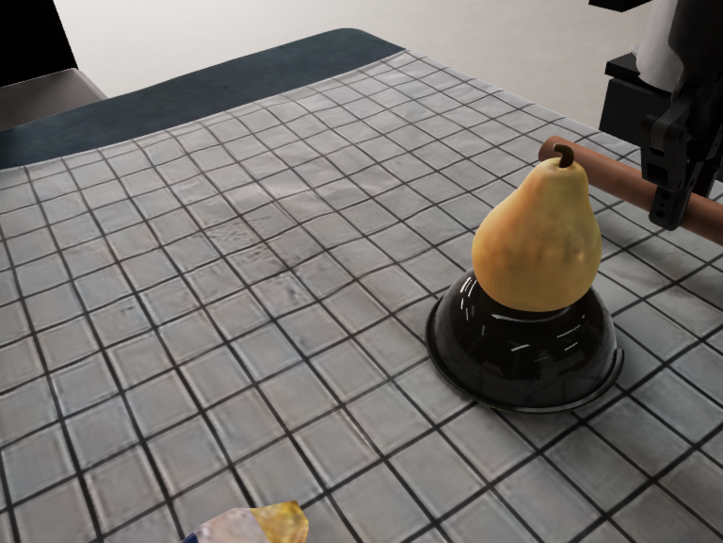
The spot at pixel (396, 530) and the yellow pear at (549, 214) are 19 cm apart.
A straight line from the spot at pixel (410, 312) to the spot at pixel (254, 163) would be 28 cm long.
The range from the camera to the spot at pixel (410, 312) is 44 cm.
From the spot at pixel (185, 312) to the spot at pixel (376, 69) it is 48 cm.
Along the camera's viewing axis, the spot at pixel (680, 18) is 36 cm out.
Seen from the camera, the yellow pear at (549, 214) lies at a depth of 32 cm.
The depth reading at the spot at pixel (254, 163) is 63 cm.
